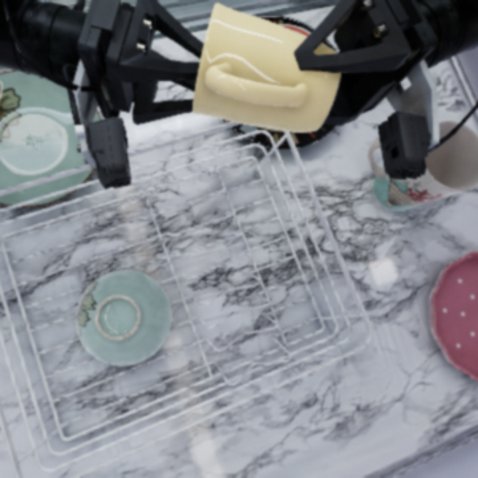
Input: Before I go further, how long is the yellow mug at (226, 85)?
[1] 10.4 cm [2] 5.8 cm
Output: 1
Input: Estimate the true distance between the yellow mug at (226, 85) and the white wire dish rack at (0, 412).
[1] 72.7 cm [2] 37.7 cm
Output: 2
Input: If I'm looking through this camera, how far away is the yellow mug at (226, 85)?
[1] 25.6 cm [2] 3.4 cm [3] 13.1 cm [4] 6.7 cm
Output: 1
